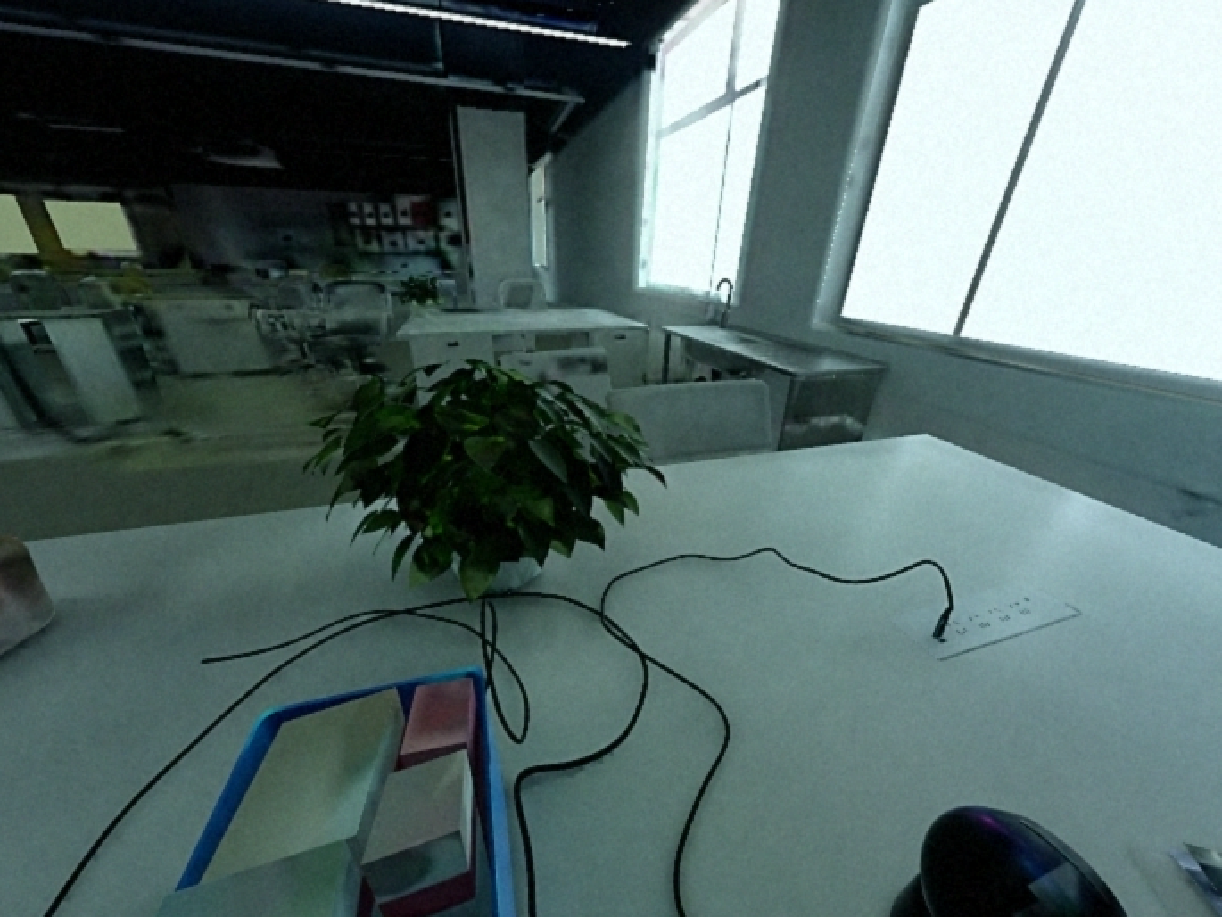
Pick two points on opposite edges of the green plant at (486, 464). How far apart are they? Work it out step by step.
Physical span ~ 37.5 cm
Edge pixels: (362, 519), (609, 410)
Span in pixels = sqrt((609 - 362)**2 + (519 - 410)**2) = 270 px
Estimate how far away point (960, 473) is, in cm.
101.1
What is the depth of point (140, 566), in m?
0.67
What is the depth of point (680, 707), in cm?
47.9
